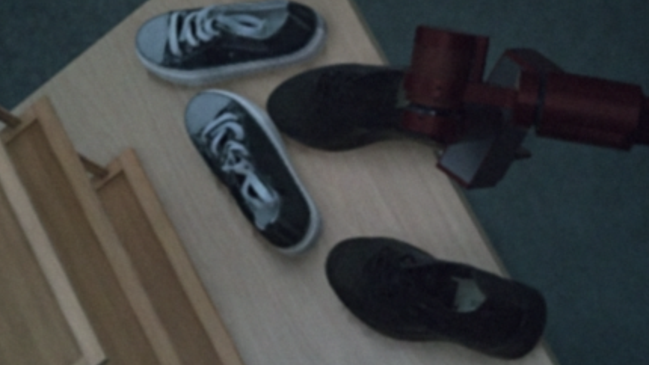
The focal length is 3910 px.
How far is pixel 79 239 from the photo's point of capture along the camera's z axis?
172.27 inches

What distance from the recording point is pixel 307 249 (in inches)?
174.50

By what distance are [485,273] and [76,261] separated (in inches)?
18.64

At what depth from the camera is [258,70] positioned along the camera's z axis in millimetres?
4547

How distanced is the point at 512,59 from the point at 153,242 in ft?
2.571

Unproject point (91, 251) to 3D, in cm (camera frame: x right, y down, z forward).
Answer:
(-26.0, 7.7, 436.1)

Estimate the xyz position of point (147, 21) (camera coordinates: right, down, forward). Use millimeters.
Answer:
(-209, -189, 4614)

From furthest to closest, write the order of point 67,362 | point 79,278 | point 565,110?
point 79,278, point 67,362, point 565,110

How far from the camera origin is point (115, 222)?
459.1 cm

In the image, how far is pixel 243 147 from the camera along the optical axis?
14.647ft

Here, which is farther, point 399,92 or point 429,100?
point 399,92

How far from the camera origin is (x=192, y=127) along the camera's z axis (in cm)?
452.4

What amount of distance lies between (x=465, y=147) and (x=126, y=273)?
1.816ft

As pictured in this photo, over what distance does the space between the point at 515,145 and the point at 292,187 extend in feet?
1.704

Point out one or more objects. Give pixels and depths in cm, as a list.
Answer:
- black sneaker [513,320]: 420.9 cm

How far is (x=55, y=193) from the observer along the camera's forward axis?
173.78 inches

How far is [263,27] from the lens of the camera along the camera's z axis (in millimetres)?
4541

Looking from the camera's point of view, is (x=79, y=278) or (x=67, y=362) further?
(x=79, y=278)
